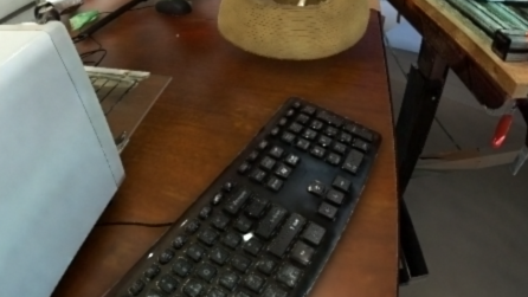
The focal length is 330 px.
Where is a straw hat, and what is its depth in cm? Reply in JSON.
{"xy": [330, 8], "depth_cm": 51.2}
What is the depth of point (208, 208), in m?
0.29
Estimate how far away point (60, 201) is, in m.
0.23
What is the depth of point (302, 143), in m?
0.36
